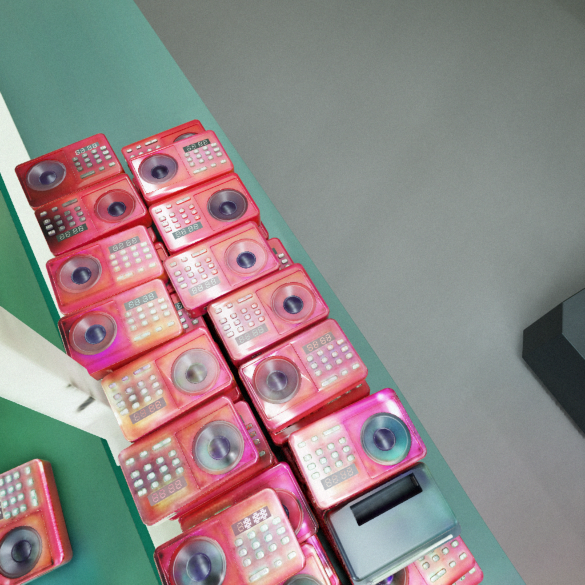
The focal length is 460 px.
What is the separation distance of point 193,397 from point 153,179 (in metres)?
0.271

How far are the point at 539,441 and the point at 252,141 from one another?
53.07 inches

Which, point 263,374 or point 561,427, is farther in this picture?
point 561,427

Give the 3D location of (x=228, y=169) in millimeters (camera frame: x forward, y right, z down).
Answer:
(553, -77, -148)

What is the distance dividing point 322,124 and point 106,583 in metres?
1.604

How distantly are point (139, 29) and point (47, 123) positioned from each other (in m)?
0.259

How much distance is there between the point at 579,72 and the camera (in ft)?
6.207

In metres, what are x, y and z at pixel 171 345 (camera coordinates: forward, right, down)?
(0.458, -0.120, 0.053)

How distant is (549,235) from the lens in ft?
5.104

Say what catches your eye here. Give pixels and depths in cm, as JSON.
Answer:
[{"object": "radio", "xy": [160, 457], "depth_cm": 41.1}]

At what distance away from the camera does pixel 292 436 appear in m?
0.424

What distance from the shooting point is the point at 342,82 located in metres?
1.840

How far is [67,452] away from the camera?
0.541m

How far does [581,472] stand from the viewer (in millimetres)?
1238

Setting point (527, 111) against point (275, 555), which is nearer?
point (275, 555)

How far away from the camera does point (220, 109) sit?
69.45 inches

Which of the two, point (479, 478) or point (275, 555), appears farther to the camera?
point (479, 478)
